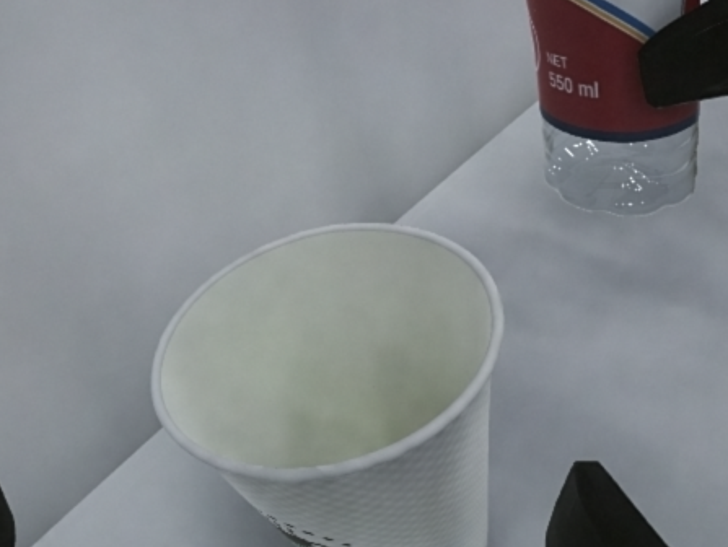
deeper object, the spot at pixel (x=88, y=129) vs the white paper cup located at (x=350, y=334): the spot at pixel (x=88, y=129)
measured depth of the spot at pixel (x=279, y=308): 19.1 cm
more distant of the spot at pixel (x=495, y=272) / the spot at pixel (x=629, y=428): the spot at pixel (x=495, y=272)
